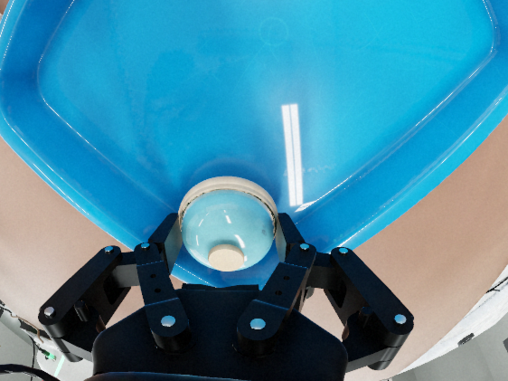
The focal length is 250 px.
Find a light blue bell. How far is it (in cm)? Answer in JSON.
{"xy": [232, 223], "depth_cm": 13.0}
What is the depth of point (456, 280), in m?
0.27
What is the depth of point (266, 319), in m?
0.06
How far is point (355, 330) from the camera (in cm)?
7.1
